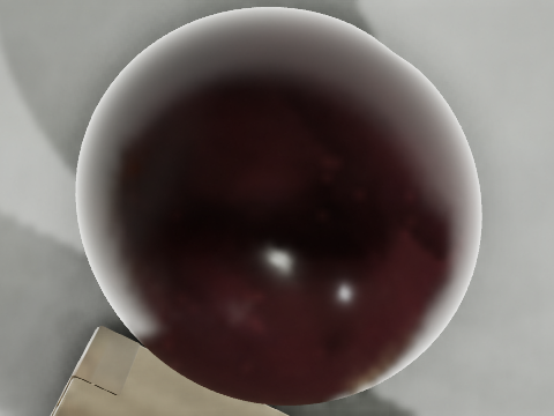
Prompt: Tell me how much more distant point (521, 287) is than point (217, 42). Tell me briefly.
Response: I'd say 47 mm.

Prompt: Tell me how much more distant point (503, 351) is than point (356, 218). Tell me briefly.
Response: I'd say 59 mm.

Prompt: Next, the distance between the dark purple plum at (328, 214) and point (521, 287). Tell me briefly.
Response: Estimated: 68 mm.

